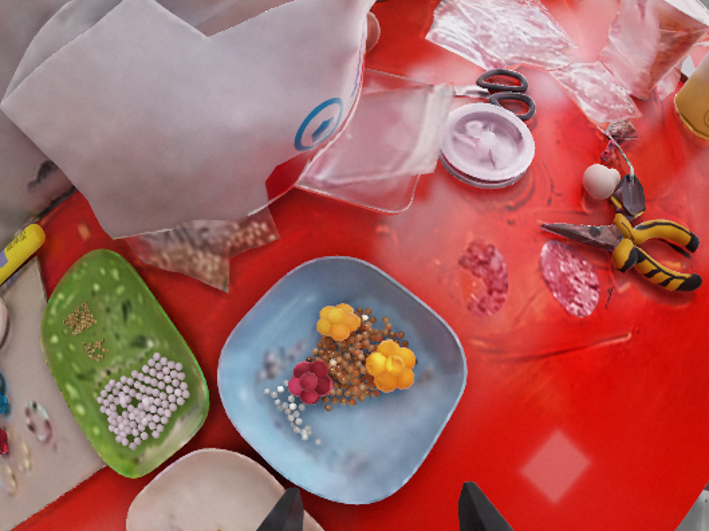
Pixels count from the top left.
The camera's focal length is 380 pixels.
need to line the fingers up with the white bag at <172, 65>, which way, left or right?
left
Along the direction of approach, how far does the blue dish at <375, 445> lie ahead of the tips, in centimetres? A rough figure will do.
Approx. 9 centimetres.
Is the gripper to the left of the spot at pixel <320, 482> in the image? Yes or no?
no
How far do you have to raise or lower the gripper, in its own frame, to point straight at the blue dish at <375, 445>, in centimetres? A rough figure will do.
In the gripper frame, the vertical correction needed to align with the blue dish at <375, 445> is 8 centimetres down.
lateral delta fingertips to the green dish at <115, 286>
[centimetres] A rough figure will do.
Roughly 21 centimetres to the left for the green dish at <115, 286>.
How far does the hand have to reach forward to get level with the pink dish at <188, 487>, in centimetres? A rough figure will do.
That'd be 7 centimetres.
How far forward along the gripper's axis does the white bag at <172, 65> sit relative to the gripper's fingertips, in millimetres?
127 millimetres forward.
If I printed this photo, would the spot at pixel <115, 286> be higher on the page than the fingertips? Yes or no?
Yes.
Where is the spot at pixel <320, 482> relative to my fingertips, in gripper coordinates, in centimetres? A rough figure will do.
In the gripper frame, the offset from the fingertips to the spot at pixel <320, 482> is 3 centimetres to the left, 9 centimetres down and 7 centimetres forward.
